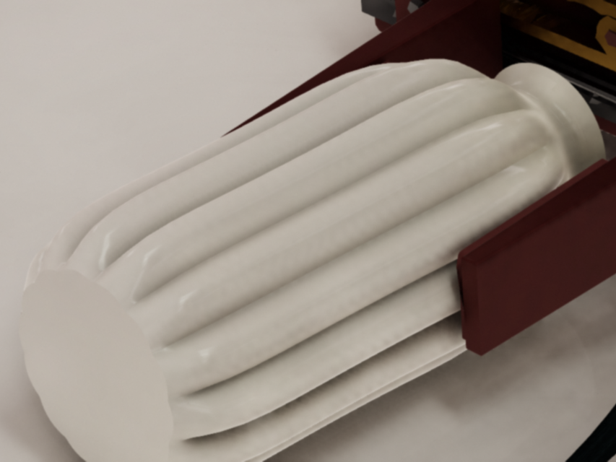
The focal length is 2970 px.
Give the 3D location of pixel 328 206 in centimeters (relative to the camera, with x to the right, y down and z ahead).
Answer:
(0.4, -0.5, 55.9)

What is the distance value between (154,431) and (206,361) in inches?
0.74

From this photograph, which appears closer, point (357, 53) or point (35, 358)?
point (35, 358)

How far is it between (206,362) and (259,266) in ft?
0.07

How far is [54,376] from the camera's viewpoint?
0.56 meters

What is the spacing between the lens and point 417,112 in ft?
1.90

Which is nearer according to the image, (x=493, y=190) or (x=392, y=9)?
(x=493, y=190)

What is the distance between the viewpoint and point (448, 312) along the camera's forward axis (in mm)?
574

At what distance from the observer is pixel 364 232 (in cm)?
56.1

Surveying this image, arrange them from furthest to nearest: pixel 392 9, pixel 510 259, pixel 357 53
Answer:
pixel 392 9 → pixel 357 53 → pixel 510 259

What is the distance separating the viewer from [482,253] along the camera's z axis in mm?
567

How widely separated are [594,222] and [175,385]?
0.322 ft

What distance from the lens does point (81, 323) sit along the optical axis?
0.55 m

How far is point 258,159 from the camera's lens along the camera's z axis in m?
0.57

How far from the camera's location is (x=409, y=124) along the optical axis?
22.70 inches

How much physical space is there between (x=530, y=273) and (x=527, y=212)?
0.040ft

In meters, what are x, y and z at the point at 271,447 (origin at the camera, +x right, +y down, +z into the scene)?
(-0.007, 0.041, 0.557)

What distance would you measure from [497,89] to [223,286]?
3.41 inches

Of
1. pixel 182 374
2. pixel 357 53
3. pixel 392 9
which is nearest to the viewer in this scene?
pixel 182 374

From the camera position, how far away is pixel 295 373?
1.800 ft

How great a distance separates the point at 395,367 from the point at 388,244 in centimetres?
2.6

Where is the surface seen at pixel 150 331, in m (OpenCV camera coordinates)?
(-0.028, 0.018, 0.535)
